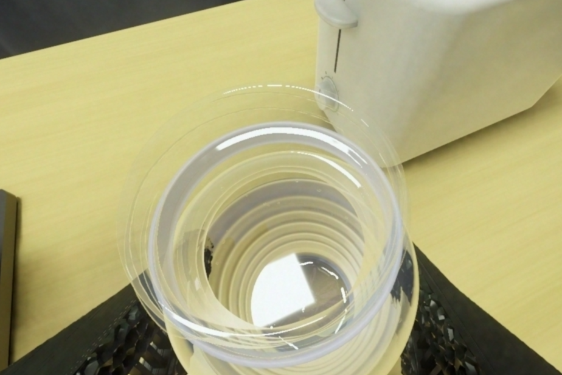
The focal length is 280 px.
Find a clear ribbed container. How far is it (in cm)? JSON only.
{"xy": [256, 159], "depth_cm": 6.1}
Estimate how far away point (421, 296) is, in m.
0.08
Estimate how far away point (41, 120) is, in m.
0.32
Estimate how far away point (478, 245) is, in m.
0.25
